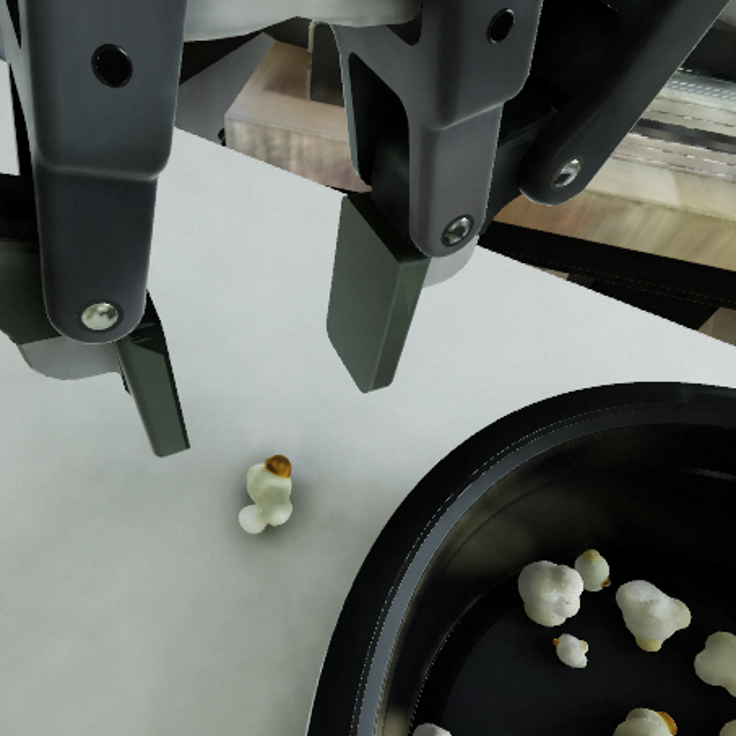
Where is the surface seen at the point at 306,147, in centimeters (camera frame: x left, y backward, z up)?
(3.9, -29.9, 11.6)

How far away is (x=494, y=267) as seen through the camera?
24.3 centimetres

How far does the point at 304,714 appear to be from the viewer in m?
0.121

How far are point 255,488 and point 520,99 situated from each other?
0.359ft

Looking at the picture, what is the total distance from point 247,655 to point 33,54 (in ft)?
0.431

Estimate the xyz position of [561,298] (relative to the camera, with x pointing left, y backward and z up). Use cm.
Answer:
(-7.7, -23.7, 2.6)

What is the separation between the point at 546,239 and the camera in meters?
0.341

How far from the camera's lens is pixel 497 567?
0.458ft

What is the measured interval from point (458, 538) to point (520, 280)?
153mm

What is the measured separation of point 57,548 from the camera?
0.439 feet

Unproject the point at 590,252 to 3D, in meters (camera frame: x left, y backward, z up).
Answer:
(-0.128, -0.344, 0.064)

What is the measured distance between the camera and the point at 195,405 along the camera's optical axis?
0.563 ft

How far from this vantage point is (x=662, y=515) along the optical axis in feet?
0.490

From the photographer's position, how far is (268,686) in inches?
4.84

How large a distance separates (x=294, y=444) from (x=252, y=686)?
0.071 m

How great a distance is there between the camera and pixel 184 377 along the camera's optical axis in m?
0.178

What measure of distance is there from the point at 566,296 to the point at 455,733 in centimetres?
17.5
